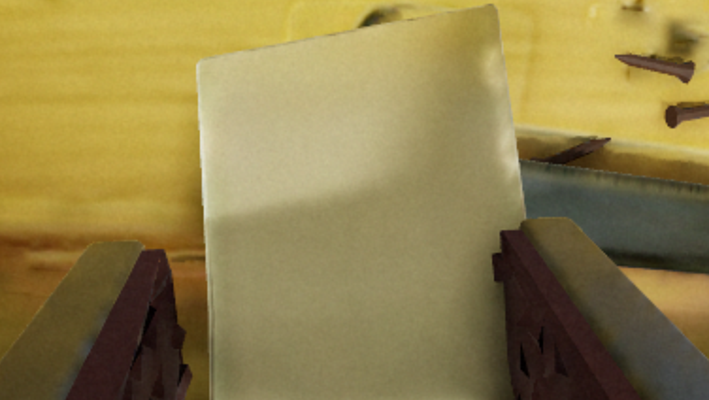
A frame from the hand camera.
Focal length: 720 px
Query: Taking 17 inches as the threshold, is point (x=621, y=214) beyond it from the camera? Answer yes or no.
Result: no
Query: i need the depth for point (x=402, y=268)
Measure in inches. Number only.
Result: 2.8
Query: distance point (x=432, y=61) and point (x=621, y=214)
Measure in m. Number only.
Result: 0.177
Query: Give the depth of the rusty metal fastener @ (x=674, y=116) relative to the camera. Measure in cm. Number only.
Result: 25.9
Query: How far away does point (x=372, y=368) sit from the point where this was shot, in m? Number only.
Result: 0.068
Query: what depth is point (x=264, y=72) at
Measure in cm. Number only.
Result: 7.5
